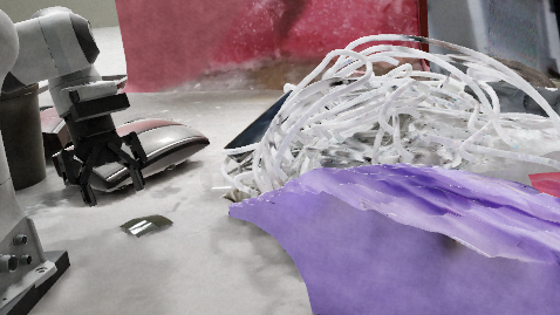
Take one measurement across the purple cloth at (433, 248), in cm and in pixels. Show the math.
Actual size: about 19.7 cm
Endpoints: (428, 314), (441, 166)
Size in pixels = sqrt((441 - 428)^2 + (314 - 166)^2) = 149 px
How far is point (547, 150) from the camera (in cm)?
91.3
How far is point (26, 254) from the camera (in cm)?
89.8
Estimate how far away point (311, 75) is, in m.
1.06
